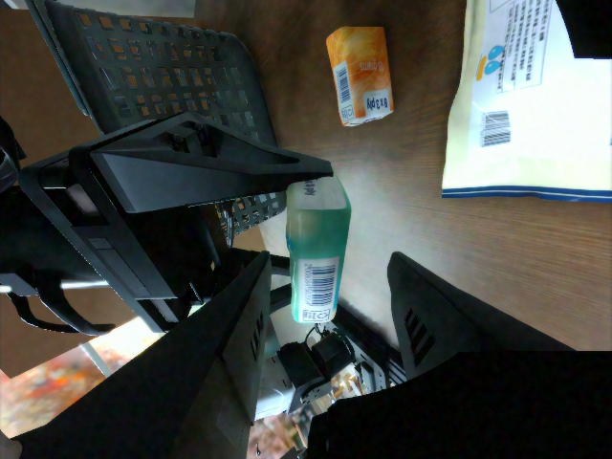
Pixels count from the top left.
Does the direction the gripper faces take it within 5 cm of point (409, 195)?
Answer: no
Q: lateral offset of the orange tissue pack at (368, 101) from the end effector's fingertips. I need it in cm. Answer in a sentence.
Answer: Taken left-right from the claw, the orange tissue pack at (368, 101) is located 4.5 cm right.
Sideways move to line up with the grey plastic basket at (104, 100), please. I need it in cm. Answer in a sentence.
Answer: Seen from the wrist camera, the grey plastic basket is offset from the fingertips by 28.5 cm left.
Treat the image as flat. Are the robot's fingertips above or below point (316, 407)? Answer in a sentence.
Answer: The robot's fingertips appear above point (316, 407) in the image.
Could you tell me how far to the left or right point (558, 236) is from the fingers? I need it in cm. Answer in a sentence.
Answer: Centering the tool tip on point (558, 236) calls for a sideways translation of 16.2 cm right.
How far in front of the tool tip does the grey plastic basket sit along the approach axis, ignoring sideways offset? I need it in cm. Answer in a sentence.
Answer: Projected onto the approach axis, the distance from the fingertips to the grey plastic basket comes to 26.3 cm.
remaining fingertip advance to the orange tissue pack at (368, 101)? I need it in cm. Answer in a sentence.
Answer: Only counting the approach direction, the orange tissue pack at (368, 101) is forward of the fingertip plane by 14.9 cm.
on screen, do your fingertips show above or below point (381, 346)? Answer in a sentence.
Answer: In the frame, the fingertips are above point (381, 346).
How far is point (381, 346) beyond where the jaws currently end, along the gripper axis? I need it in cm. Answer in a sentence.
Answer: Along the gripper's pointing direction, point (381, 346) lies ahead of the fingertips by 10.0 cm.
